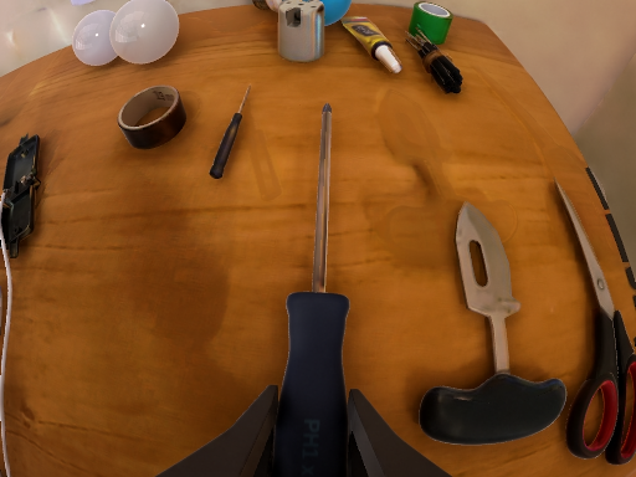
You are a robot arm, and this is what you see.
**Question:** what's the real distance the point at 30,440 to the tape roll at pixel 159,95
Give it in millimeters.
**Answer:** 222 millimetres

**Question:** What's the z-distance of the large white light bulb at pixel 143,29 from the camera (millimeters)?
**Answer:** 170 millimetres

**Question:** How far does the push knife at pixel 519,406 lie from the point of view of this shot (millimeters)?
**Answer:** 100 millimetres

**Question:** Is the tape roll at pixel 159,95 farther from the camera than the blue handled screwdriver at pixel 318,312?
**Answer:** yes

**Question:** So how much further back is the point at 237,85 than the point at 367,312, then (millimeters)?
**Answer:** 63 millimetres

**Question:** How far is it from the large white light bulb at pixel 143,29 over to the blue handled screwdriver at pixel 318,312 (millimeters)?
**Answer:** 228 millimetres

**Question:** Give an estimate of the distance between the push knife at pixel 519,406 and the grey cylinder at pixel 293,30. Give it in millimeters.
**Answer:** 250 millimetres

